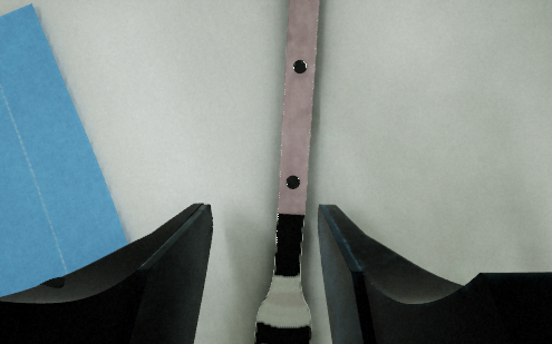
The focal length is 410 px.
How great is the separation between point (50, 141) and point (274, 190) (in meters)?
0.097

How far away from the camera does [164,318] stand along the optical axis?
9.7cm

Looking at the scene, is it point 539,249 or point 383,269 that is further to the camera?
point 539,249

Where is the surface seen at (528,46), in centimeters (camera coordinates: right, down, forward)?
(10.5, -5.2, 16.8)

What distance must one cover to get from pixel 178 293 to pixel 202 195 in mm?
69

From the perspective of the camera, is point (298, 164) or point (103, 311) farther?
point (298, 164)

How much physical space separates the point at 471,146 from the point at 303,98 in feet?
0.241

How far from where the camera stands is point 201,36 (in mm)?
172

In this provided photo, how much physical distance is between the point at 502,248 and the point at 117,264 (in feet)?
0.502

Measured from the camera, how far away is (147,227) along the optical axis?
0.571 feet

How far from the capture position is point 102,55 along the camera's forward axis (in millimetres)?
174

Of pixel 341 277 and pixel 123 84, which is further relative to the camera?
pixel 123 84

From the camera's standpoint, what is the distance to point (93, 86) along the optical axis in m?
0.174

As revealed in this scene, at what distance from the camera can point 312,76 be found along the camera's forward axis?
16.1 cm

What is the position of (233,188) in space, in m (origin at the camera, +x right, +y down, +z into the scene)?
(-0.018, 0.007, 0.173)

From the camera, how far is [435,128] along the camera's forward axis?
17.0 centimetres

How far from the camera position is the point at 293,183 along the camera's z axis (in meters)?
0.160
